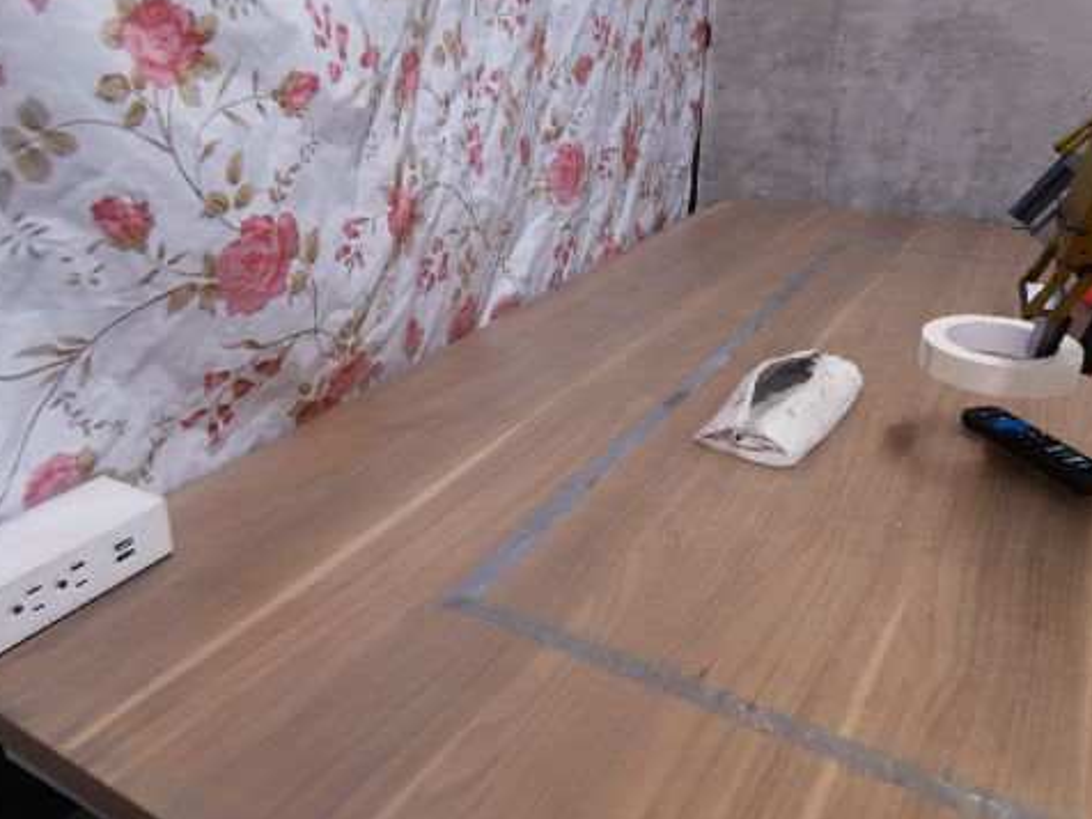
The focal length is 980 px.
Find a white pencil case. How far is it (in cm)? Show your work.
Pixel: (788, 425)
Edges: (743, 377), (821, 443)
Span in pixels = √((821 − 743)² + (443 − 377)²) = 102 px
True span ≈ 8.6 cm
Depth = focal length × true span / span in pixels = 980 × 8.6 / 102 = 82.6 cm
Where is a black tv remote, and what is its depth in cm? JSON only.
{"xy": [1047, 448], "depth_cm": 78.2}
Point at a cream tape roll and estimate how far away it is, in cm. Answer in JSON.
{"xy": [1022, 375], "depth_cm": 71.4}
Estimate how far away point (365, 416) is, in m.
0.90
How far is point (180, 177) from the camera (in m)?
0.66
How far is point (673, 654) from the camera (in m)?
0.58
